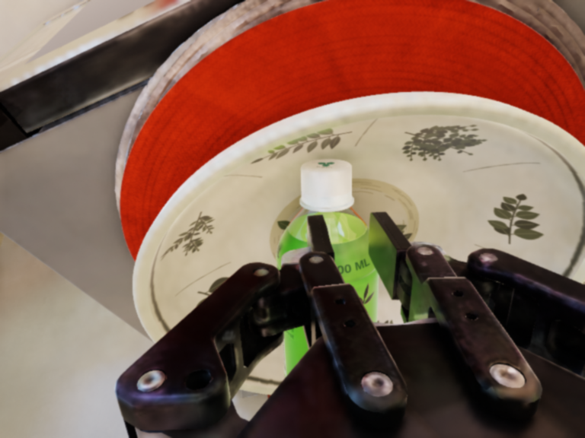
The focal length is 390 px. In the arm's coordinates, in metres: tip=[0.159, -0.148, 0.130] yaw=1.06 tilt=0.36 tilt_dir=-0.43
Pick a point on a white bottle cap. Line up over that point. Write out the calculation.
White bottle cap: at (319, 172)
Going straight down, the gripper lands at: (319, 138)
Error right in the image: about -0.004 m
Error up in the image: about -0.003 m
Image right, in the arm's axes = (cos(yaw), sin(yaw)) = (cos(1.06), sin(1.06)) = (0.489, 0.872)
Image up, in the arm's axes = (-sin(yaw), cos(yaw)) = (-0.872, 0.489)
Move = error right * image right + error up * image up = -0.004 * (0.489, 0.872) + (-0.003) * (-0.872, 0.489) = (0.001, -0.005) m
Target = tip + move = (0.159, -0.148) + (0.001, -0.005) = (0.160, -0.153) m
Distance to move = sqrt(0.001^2 + (-0.005)^2) = 0.005 m
Lined up before the move (within 0.02 m)? 0.005 < 0.02, so yes
